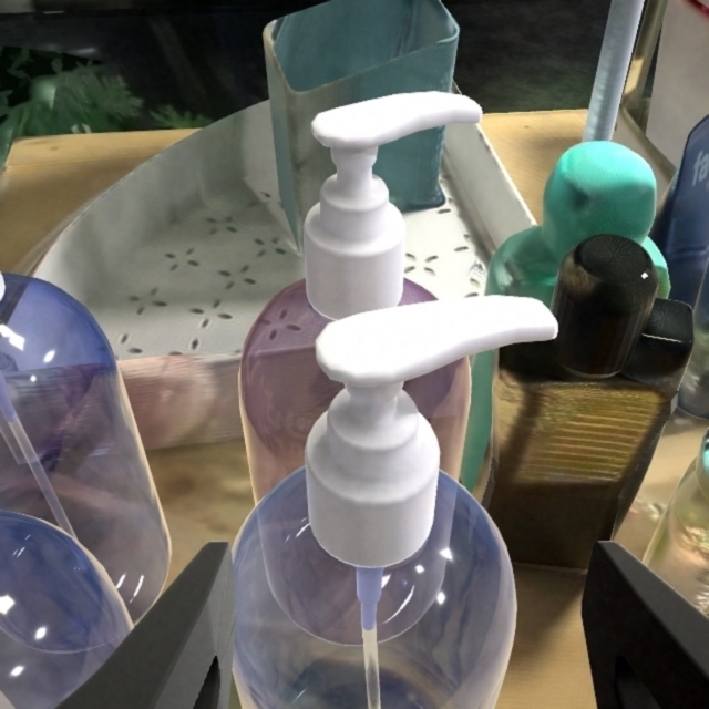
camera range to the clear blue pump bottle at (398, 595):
169mm
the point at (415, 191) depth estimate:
484mm
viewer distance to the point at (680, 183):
324mm
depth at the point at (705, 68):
478mm
